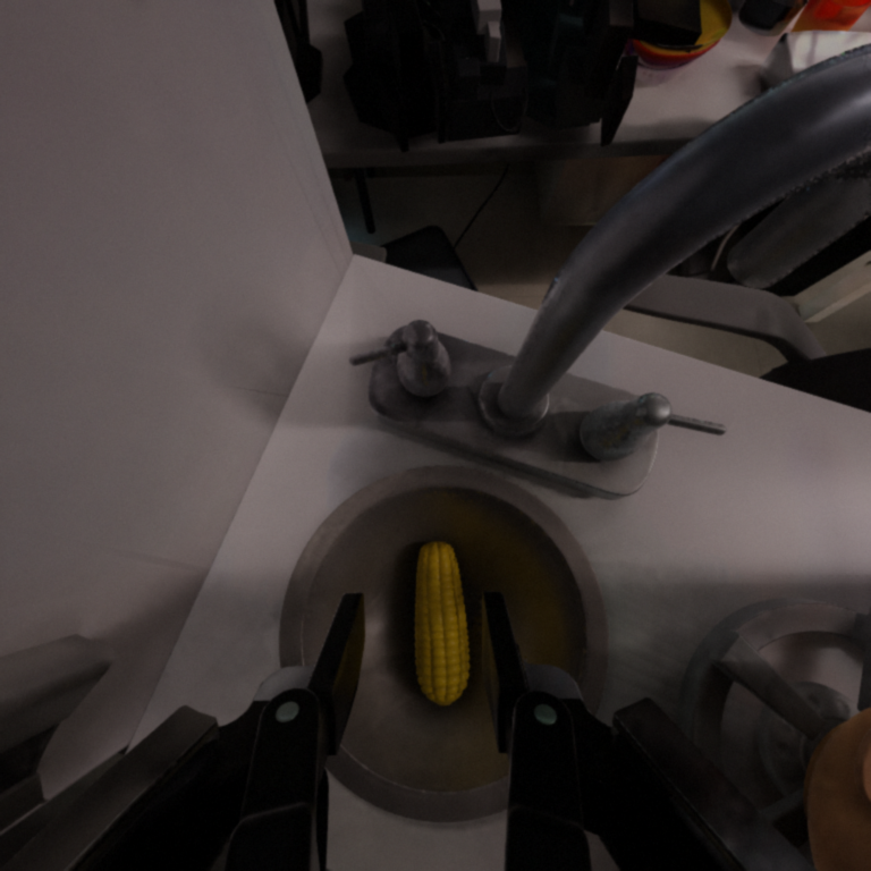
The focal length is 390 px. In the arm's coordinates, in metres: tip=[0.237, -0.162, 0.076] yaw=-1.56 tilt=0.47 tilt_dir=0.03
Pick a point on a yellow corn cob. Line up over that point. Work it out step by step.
Yellow corn cob: at (440, 681)
Where the gripper would land: (430, 576)
Offset right in the image ≈ 0.006 m
Offset up in the image ≈ -0.052 m
Image right, in the arm's axes = (cos(yaw), sin(yaw)) = (cos(-1.56), sin(-1.56)) = (0.011, -1.000)
Image up, in the arm's axes = (-sin(yaw), cos(yaw)) = (1.000, 0.011)
Move = offset right × image right + offset up × image up = 0.006 × (0.011, -1.000) + (-0.052) × (1.000, 0.011) = (-0.052, -0.007) m
Goal = tip + move = (0.237, -0.162) + (-0.052, -0.007) = (0.185, -0.169) m
Length of the move = √((-0.052)² + (-0.007)²) = 0.052 m
Lined up already (within 0.02 m)? 0.052 ≥ 0.02, so no
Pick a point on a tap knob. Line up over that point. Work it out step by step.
Tap knob: at (415, 370)
Where the gripper would land: (430, 576)
Offset right in the image ≈ -0.005 m
Offset up in the image ≈ 0.099 m
Image right, in the arm's axes = (cos(yaw), sin(yaw)) = (cos(-1.56), sin(-1.56)) = (0.011, -1.000)
Image up, in the arm's axes = (-sin(yaw), cos(yaw)) = (1.000, 0.011)
Move = offset right × image right + offset up × image up = -0.005 × (0.011, -1.000) + 0.099 × (1.000, 0.011) = (0.099, 0.006) m
Goal = tip + move = (0.237, -0.162) + (0.099, 0.006) = (0.336, -0.156) m
Length of the move = √(0.099² + 0.006²) = 0.099 m
Lined up already (within 0.02 m)? 0.099 ≥ 0.02, so no
